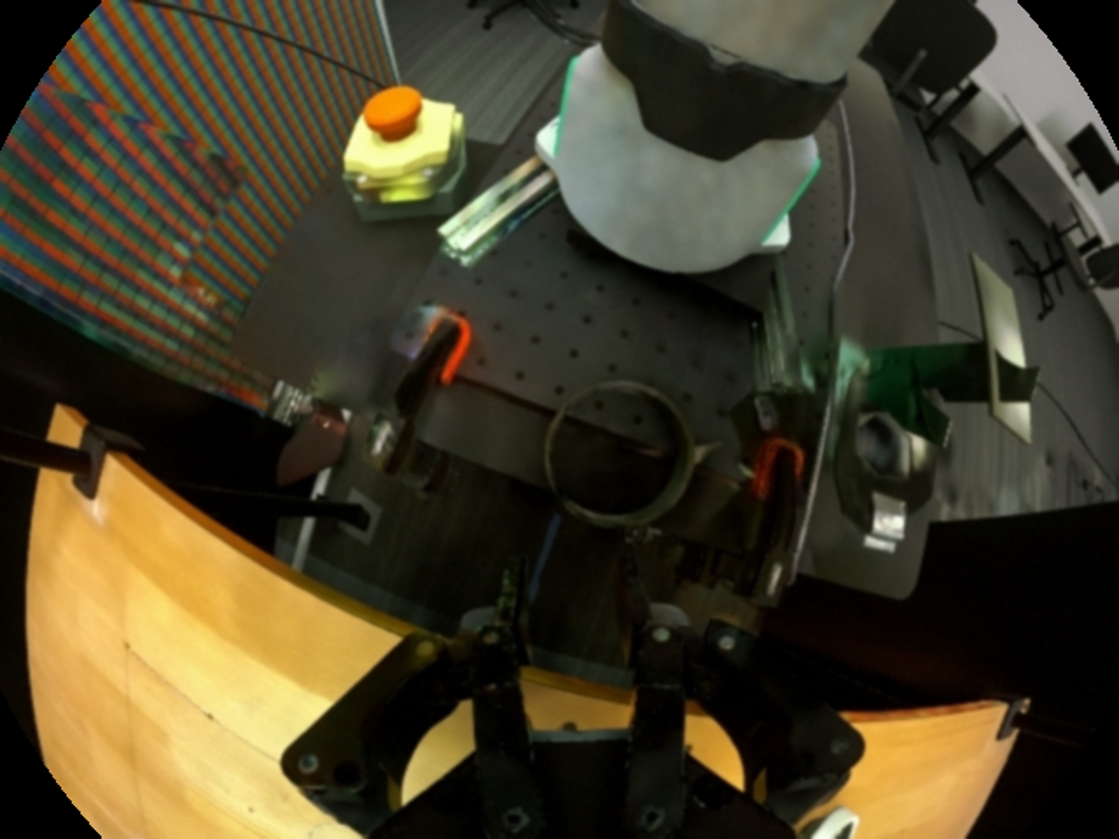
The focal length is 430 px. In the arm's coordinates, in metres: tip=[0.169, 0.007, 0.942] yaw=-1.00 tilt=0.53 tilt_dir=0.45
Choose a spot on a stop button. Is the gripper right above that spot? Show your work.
Stop button: pixel (410, 130)
Going straight down, the gripper lands at: (534, 520)
Error right in the image ≈ -0.105 m
Error up in the image ≈ 0.267 m
Image right, in the arm's axes = (cos(yaw), sin(yaw)) = (cos(-1.00), sin(-1.00)) = (0.540, -0.841)
Image up, in the arm's axes = (-sin(yaw), cos(yaw)) = (0.841, 0.540)
Move = error right × image right + error up × image up = -0.105 × (0.540, -0.841) + 0.267 × (0.841, 0.540) = (0.168, 0.232) m
Target = tip + move = (0.169, 0.007) + (0.168, 0.232) = (0.337, 0.239) m
Length of the move = √(0.168² + 0.232²) = 0.286 m
Lined up (within 0.02 m)? 0.286 ≥ 0.02, so no
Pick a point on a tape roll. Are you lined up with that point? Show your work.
Tape roll: pixel (679, 430)
Going straight down, the gripper lands at: (534, 520)
Error right in the image ≈ 0.068 m
Error up in the image ≈ 0.069 m
Image right, in the arm's axes = (cos(yaw), sin(yaw)) = (cos(-1.00), sin(-1.00)) = (0.540, -0.841)
Image up, in the arm's axes = (-sin(yaw), cos(yaw)) = (0.841, 0.540)
Move = error right × image right + error up × image up = 0.068 × (0.540, -0.841) + 0.069 × (0.841, 0.540) = (0.095, -0.020) m
Target = tip + move = (0.169, 0.007) + (0.095, -0.020) = (0.264, -0.013) m
Length of the move = √(0.095² + (-0.020)²) = 0.097 m
Lined up (within 0.02 m)? 0.097 ≥ 0.02, so no
